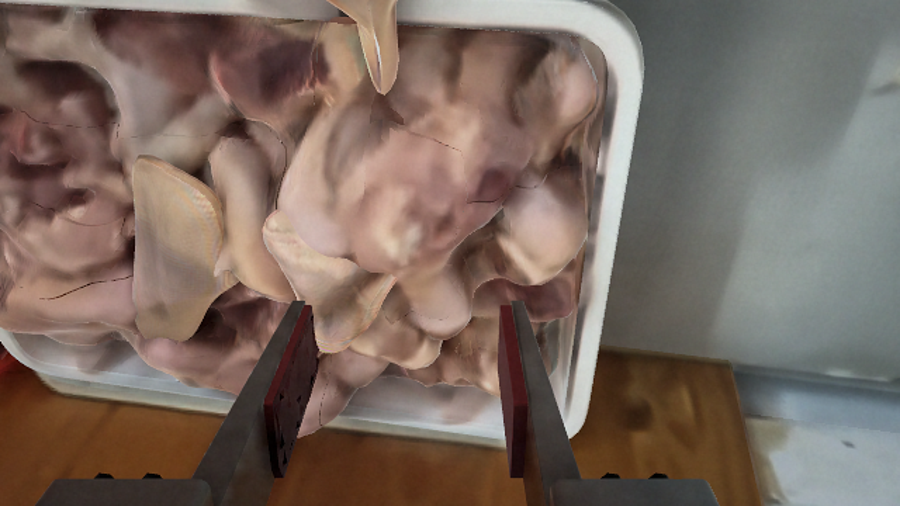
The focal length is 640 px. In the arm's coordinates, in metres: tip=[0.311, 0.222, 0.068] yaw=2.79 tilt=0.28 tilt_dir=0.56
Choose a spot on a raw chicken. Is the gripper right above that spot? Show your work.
Raw chicken: at (163, 190)
Going straight down, the gripper lands at: (469, 147)
Gap right in the picture ≈ -0.139 m
Gap up in the picture ≈ -0.030 m
Picture right, in the arm's axes = (cos(yaw), sin(yaw)) = (cos(2.79), sin(2.79)) = (-0.939, 0.344)
Picture up, in the arm's axes = (-sin(yaw), cos(yaw)) = (-0.344, -0.939)
Move = gap right × picture right + gap up × picture up = -0.139 × (-0.939, 0.344) + (-0.030) × (-0.344, -0.939) = (0.141, -0.020) m
Target = tip + move = (0.311, 0.222) + (0.141, -0.020) = (0.452, 0.202) m
Distance to move = √(0.141² + (-0.020)²) = 0.142 m
Lined up (within 0.02 m)? 0.142 ≥ 0.02, so no
